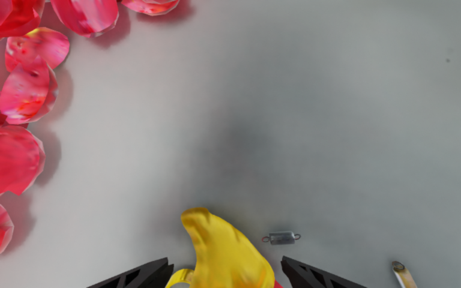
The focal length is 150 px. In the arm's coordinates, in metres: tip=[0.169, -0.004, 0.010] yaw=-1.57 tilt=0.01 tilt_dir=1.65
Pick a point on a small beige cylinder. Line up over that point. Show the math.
Small beige cylinder: at (403, 281)
Going straight down, the gripper lands at: (227, 254)
Error right in the image: about 0.111 m
Error up in the image: about -0.015 m
Image right, in the arm's axes = (cos(yaw), sin(yaw)) = (cos(-1.57), sin(-1.57)) = (0.001, -1.000)
Image up, in the arm's axes = (-sin(yaw), cos(yaw)) = (1.000, 0.001)
Move = error right * image right + error up * image up = 0.111 * (0.001, -1.000) + (-0.015) * (1.000, 0.001) = (-0.015, -0.111) m
Target = tip + move = (0.169, -0.004) + (-0.015, -0.111) = (0.154, -0.115) m
Distance to move = sqrt((-0.015)^2 + (-0.111)^2) = 0.112 m
Lined up to begin with (within 0.02 m)? 0.112 >= 0.02, so no
